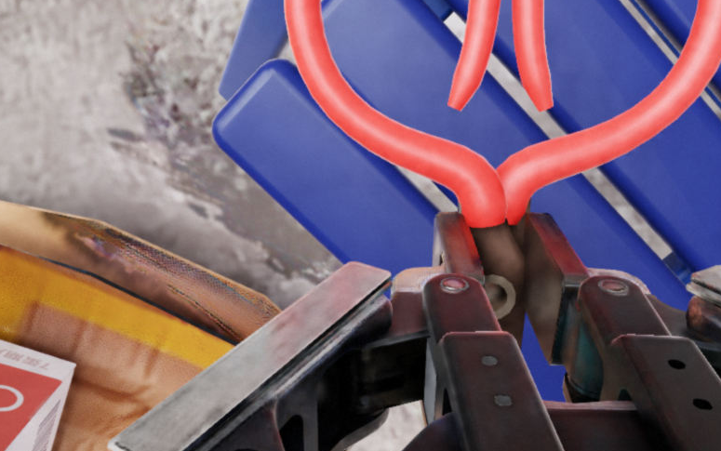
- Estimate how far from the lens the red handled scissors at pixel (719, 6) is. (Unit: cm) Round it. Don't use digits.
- Fifteen centimetres
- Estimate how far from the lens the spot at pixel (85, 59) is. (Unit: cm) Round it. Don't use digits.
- Forty-nine centimetres
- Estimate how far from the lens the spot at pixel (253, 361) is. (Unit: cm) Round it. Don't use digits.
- Ten centimetres
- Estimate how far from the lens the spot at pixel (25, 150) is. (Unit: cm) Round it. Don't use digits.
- Fifty-one centimetres
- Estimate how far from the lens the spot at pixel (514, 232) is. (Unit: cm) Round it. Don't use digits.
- Seventeen centimetres
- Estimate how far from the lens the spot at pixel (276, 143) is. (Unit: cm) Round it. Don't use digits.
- Twenty-six centimetres
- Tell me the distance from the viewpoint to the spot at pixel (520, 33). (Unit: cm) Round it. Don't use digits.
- Fifteen centimetres
